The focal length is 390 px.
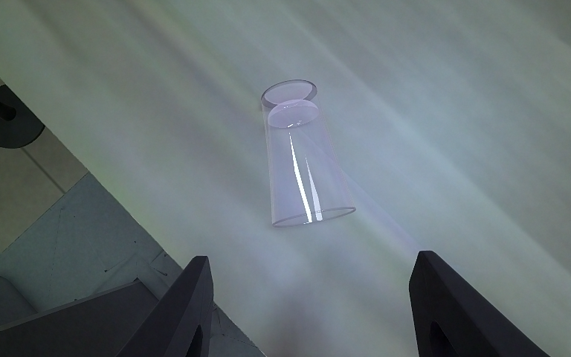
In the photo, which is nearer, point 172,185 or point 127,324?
point 172,185

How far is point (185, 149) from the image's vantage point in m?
0.17

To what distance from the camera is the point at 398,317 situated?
0.17 meters

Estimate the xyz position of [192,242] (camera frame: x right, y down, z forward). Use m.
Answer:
(-0.040, 0.028, 0.169)

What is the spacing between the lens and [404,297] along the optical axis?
16.6 cm

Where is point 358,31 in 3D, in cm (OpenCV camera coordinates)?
(3.4, -6.8, 18.2)

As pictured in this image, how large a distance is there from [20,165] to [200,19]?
941 mm

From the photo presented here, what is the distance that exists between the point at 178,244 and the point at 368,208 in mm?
84

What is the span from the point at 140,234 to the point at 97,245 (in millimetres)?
72

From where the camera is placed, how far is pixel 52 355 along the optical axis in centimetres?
35.0

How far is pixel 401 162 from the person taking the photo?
0.571ft

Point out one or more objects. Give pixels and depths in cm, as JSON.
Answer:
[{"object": "clear shot glass", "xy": [326, 196], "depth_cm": 14.0}]

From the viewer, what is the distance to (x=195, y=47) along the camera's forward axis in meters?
0.18

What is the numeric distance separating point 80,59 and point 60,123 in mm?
31

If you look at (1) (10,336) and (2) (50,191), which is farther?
(2) (50,191)

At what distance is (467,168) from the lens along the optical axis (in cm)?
17.4

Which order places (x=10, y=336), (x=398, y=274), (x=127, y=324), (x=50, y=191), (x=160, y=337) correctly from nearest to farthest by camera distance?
(x=160, y=337)
(x=398, y=274)
(x=10, y=336)
(x=127, y=324)
(x=50, y=191)

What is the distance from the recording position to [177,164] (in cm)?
17.3
